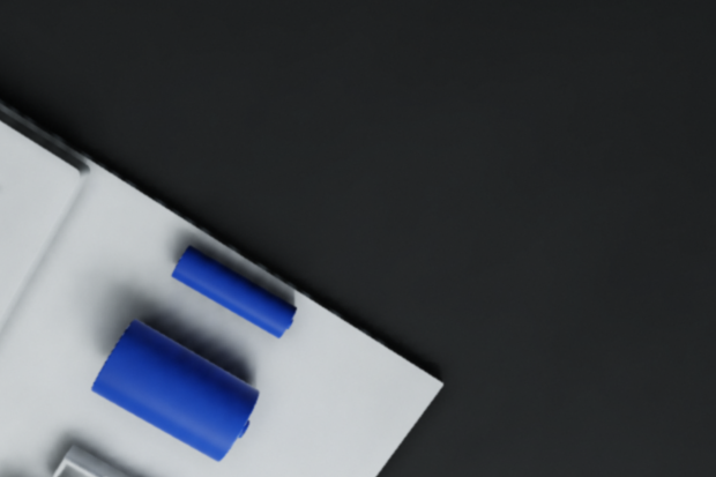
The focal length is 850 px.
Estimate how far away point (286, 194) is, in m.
0.342
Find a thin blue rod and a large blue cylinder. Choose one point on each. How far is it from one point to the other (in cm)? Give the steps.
Thin blue rod: pixel (266, 308), depth ≈ 33.4 cm
Large blue cylinder: pixel (210, 417), depth ≈ 32.7 cm
Difference across the image ≈ 4.7 cm
Depth difference = 33.4 - 32.7 = 0.7 cm
Total distance = √(difference across the image² + depth difference²) = √(4.7² + 0.7²) = 4.8 cm
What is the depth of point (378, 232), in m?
0.346
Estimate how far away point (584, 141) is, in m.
0.335
